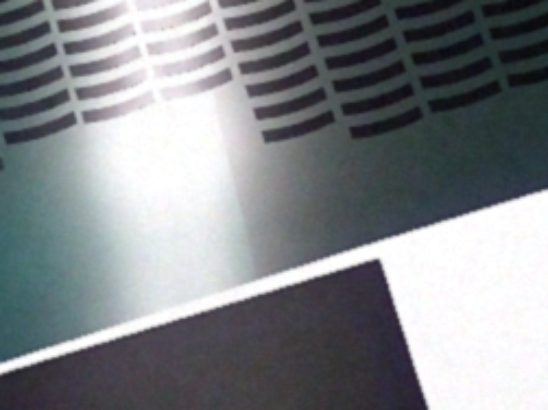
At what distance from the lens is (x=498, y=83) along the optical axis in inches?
10.93

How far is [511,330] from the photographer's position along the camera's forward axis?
268 millimetres

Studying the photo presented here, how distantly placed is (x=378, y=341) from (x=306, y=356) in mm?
15

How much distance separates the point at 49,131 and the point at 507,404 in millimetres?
108

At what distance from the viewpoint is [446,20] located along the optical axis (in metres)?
0.280

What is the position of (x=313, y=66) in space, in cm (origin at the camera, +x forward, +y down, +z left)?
(27.7, -2.9, -0.8)

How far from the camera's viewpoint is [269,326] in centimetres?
26.6

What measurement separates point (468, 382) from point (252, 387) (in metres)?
0.043

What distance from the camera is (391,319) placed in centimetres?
26.7

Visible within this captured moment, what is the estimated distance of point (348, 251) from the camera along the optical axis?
0.270 meters

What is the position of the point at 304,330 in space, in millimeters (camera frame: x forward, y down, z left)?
(266, 25, -6)

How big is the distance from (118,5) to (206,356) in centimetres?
7.6

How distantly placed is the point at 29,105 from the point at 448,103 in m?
0.087

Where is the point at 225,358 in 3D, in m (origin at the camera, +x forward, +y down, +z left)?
(0.264, 0.031, 0.010)

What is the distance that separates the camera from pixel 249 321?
0.266 m

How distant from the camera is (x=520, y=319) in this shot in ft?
0.880

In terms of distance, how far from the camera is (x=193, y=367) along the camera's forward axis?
263 millimetres

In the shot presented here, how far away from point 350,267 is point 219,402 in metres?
0.038
